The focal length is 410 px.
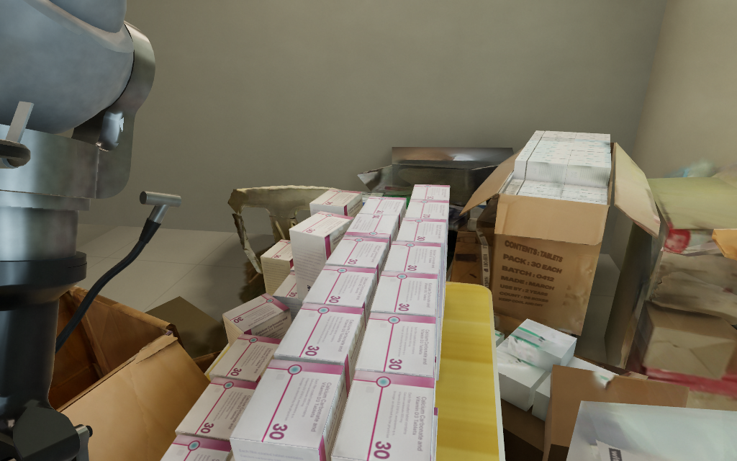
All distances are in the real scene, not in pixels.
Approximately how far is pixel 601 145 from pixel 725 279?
443 mm

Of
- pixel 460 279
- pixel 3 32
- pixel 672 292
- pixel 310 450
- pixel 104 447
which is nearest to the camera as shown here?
pixel 3 32

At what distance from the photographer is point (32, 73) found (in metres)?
0.168

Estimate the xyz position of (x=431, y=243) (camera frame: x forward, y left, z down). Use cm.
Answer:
(42.2, -6.5, 1.4)

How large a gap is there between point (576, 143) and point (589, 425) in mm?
903

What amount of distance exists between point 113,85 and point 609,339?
1603 mm

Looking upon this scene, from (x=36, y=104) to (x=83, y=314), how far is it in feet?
0.425

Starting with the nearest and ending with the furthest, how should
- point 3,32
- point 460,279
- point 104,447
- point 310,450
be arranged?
point 3,32 < point 310,450 < point 104,447 < point 460,279

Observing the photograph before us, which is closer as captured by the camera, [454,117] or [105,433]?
[105,433]

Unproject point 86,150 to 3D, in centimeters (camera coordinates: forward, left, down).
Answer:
(19.4, 13.3, -3.7)

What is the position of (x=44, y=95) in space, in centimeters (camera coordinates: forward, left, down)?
(17.6, 13.9, -5.8)

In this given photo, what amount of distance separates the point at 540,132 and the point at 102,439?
1.369 metres

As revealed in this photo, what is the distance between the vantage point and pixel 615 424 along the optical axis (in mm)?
516

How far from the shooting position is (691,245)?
0.945 meters

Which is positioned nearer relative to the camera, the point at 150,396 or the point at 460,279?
the point at 150,396

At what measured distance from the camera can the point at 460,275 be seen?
1.272 meters

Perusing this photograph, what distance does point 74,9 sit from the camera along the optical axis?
0.173m

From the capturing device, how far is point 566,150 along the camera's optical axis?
1.129 metres

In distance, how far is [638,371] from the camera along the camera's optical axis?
3.212 feet

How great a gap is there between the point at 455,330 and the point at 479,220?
2.941 ft

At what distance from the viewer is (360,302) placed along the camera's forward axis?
33.3cm

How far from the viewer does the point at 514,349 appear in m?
0.902

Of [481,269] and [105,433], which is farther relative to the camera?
[481,269]
